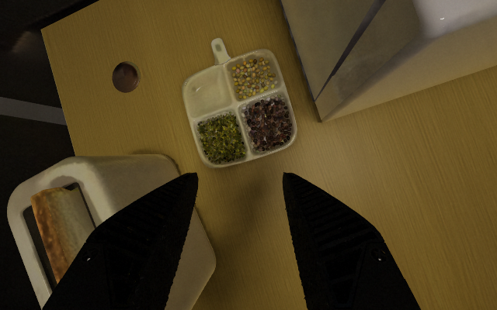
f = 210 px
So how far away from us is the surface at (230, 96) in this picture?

~34.2 centimetres

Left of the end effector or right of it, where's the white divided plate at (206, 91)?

left

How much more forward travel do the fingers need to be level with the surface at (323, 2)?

~12.2 centimetres

